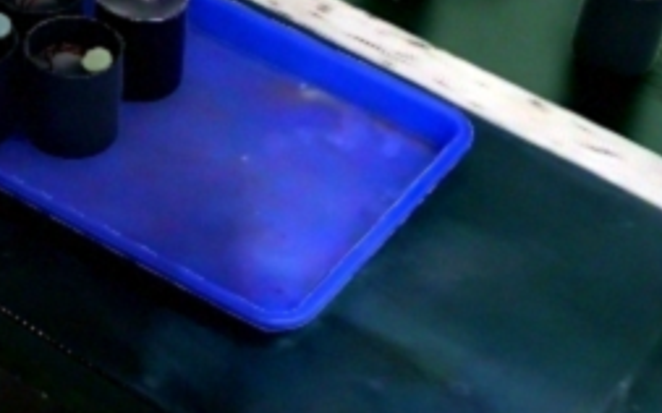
Q1. What's the depth to the blue tray at (252, 113)? (Unit: centimeters) Answer in a sentence.
A1. The distance from the camera to the blue tray at (252, 113) comes out to 115.9 centimeters.

Q2. For this image, determine the depth of the point at (137, 9). (Unit: centimeters) Answer in a sentence.
A2. Relative to the camera, the point at (137, 9) sits at a depth of 111.5 centimeters.

Q3. In this picture, how far from the camera is the point at (556, 388)? (Unit: centimeters) Answer in a sentence.
A3. The scene depth at the point at (556, 388) is 101.7 centimeters.

Q4. Tell me the distance from the camera to the point at (98, 179). (Unit: centimeters) Answer in a sentence.
A4. Relative to the camera, the point at (98, 179) sits at a depth of 109.3 centimeters.

Q5. How far from the camera would you say the point at (595, 314) is? (Unit: centimeters) Answer in a sentence.
A5. The image puts the point at (595, 314) at a depth of 106.6 centimeters.

